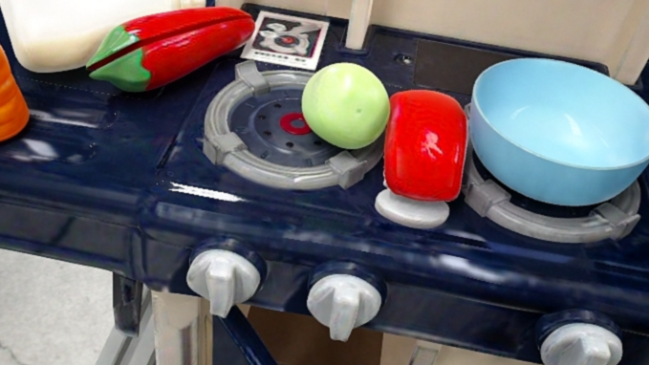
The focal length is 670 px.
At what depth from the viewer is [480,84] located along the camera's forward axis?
276mm

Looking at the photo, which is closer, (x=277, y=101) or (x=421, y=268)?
(x=421, y=268)

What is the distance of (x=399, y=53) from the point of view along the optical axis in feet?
1.16

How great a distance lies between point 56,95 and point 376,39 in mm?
165

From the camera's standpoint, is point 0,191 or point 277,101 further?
point 277,101

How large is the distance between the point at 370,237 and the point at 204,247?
0.06 meters

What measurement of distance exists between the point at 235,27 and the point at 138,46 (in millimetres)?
50

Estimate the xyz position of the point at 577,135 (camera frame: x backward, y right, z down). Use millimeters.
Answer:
(-293, 110, -21)

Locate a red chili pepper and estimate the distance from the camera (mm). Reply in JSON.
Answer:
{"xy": [169, 62], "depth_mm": 289}

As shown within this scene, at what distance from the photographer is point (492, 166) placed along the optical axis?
0.26 metres

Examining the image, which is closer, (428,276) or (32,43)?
(428,276)

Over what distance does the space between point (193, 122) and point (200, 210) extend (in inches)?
2.04

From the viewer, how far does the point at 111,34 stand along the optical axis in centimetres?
28.4

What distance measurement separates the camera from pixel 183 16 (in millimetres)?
297

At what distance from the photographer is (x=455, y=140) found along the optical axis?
0.840 feet

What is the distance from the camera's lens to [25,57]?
290mm

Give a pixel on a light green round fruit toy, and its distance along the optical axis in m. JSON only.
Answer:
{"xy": [340, 103], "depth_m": 0.251}

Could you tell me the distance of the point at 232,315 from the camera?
276 millimetres

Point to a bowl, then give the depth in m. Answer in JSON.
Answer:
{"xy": [561, 152], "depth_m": 0.288}

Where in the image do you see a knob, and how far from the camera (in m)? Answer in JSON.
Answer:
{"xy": [580, 359], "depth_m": 0.236}

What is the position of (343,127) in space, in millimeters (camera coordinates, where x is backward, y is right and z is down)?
(-255, 7, -21)
